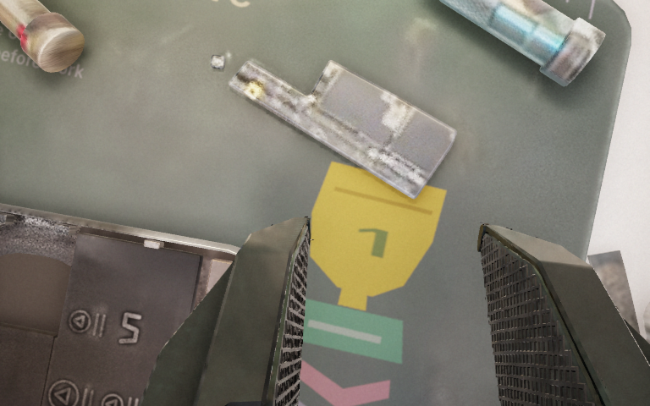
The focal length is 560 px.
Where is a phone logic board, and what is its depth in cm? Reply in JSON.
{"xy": [381, 139], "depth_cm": 17.2}
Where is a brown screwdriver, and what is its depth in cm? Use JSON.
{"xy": [33, 18], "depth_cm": 16.6}
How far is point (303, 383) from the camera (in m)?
0.172
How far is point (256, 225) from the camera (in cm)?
17.5
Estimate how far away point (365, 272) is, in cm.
17.3
